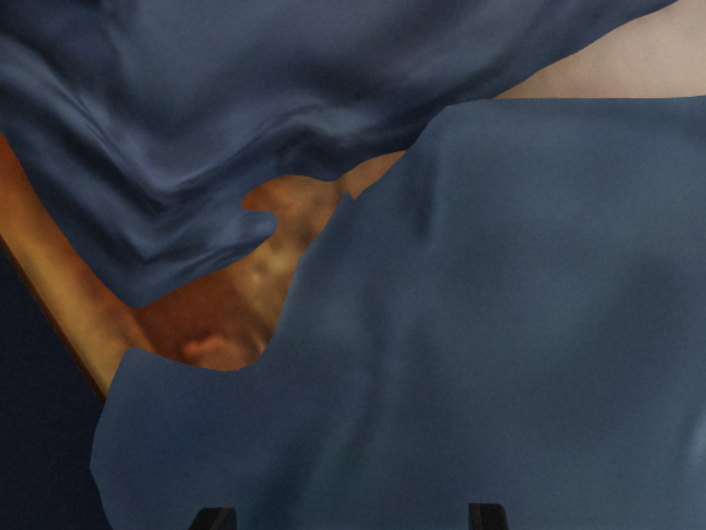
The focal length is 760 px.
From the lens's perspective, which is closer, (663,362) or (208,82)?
(663,362)

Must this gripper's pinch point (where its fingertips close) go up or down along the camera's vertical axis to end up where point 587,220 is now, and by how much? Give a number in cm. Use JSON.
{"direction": "up", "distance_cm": 7.5}

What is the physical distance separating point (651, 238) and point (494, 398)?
3.44 inches

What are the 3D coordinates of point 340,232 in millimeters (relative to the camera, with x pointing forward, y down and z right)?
(297, -13, -5)

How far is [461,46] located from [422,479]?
0.594 ft

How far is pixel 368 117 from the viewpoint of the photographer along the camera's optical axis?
0.33 meters

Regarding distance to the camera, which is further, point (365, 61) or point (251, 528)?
point (365, 61)

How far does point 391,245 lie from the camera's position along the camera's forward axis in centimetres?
30.2

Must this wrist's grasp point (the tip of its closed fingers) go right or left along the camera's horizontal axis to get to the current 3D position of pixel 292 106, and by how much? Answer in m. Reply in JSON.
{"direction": "left", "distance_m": 0.026}

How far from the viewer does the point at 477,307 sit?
11.84 inches

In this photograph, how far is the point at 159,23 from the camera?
322 millimetres

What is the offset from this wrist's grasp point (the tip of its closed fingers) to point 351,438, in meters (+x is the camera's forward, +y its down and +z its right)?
(0.143, 0.010, -0.001)

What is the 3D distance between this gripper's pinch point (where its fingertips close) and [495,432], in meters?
0.15

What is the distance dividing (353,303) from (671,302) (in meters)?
0.12

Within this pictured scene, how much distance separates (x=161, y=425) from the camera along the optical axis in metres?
0.29

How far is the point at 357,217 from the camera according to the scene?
298 millimetres

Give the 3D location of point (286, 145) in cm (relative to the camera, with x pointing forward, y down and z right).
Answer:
(32.4, -5.0, -2.8)

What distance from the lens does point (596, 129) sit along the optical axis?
295mm

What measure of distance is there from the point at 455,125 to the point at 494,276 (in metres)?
0.06

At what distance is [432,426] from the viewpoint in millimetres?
303

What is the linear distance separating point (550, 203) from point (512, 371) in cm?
6.6

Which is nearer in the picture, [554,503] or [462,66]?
[554,503]

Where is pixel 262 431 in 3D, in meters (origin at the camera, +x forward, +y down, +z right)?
(0.296, 0.064, -0.035)

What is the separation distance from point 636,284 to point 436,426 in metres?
0.10

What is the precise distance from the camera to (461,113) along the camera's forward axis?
0.30 m
